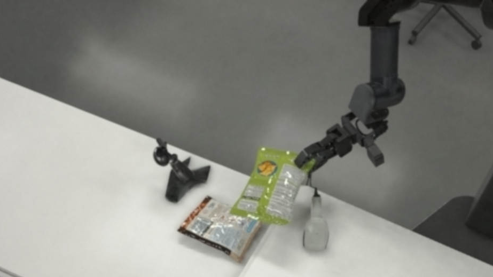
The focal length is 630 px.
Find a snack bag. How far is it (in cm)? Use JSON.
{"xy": [220, 234], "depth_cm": 175.9}
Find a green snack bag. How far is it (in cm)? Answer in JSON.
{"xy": [273, 177], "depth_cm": 171.7}
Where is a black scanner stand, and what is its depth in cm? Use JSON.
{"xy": [177, 180], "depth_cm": 188.3}
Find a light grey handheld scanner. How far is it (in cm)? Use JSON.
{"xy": [318, 235], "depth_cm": 170.8}
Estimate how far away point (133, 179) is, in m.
1.906
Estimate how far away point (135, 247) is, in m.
1.759
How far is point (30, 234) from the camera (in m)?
1.762
